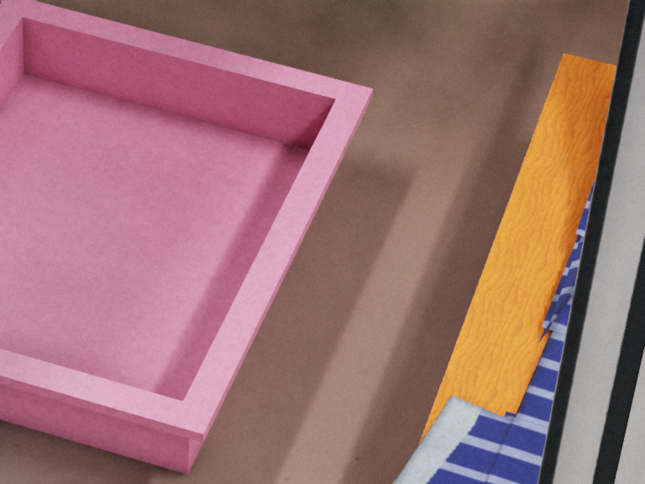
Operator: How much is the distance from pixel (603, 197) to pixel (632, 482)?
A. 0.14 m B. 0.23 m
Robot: A.
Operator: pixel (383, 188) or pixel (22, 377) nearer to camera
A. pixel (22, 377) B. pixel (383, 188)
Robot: A.
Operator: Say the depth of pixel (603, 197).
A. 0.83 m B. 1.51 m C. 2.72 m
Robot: A.
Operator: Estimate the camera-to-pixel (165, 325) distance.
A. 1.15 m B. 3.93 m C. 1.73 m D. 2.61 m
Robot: C.
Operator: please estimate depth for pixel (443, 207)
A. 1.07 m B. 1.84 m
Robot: B.
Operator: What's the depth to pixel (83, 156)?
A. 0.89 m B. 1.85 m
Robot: B.
